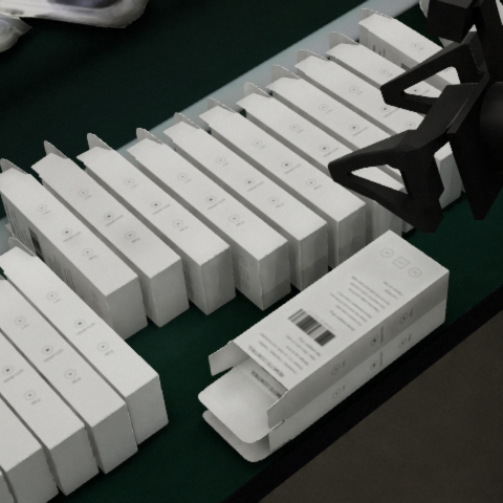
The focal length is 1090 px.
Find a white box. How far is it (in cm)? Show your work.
Position in the image: (309, 325)
Edges: (212, 413), (428, 255)
Apparent span = √((428 − 212)² + (413 − 255)²) = 268 px
Real span ≈ 20.0 cm
Depth = focal length × real span ÷ apparent span = 1090 × 20.0 ÷ 268 = 81.3 cm
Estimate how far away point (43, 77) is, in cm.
114.6
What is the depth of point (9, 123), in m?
1.099
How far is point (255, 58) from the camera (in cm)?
112.4
